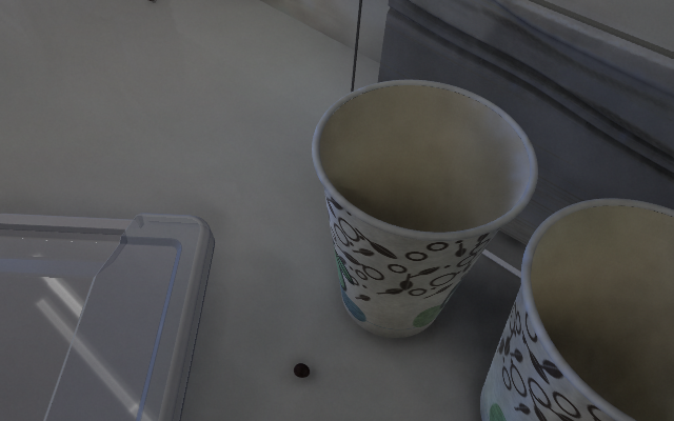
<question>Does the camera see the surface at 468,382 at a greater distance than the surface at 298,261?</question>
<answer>no</answer>
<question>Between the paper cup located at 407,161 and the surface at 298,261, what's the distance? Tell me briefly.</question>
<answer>Around 91 mm.</answer>
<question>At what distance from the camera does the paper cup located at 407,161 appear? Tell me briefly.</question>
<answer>The depth is 259 mm.</answer>
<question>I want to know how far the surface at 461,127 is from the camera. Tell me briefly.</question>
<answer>Maybe 235 mm.</answer>
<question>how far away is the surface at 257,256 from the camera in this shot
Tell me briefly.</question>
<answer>Depth: 302 mm.</answer>
